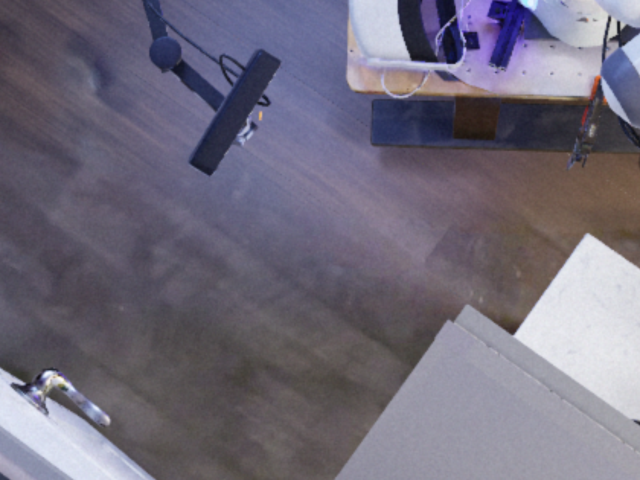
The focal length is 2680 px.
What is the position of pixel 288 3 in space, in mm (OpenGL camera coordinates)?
(-54, 411, -4665)

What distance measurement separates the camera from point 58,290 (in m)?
4.609

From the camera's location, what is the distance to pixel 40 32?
4.679m

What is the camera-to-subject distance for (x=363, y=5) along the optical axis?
3.792 meters

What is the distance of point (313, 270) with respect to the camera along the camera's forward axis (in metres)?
4.592

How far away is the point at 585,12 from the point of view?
368.6 cm

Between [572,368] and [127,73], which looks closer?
[572,368]

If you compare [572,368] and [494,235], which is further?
[494,235]

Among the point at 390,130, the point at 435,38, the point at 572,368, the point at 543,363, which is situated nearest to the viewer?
the point at 543,363

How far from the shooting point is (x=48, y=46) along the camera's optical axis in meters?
4.674

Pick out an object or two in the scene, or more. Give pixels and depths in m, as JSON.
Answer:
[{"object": "headset", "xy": [389, 28], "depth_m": 3.789}]

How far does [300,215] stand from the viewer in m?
4.608

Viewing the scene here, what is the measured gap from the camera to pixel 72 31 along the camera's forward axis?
4676mm

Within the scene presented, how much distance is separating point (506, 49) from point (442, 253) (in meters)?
0.812

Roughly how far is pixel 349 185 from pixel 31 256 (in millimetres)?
562

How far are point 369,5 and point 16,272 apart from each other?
3.567 ft

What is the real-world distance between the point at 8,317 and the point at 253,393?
44.2 centimetres

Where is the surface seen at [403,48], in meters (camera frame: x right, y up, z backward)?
(0.118, 0.272, -3.792)
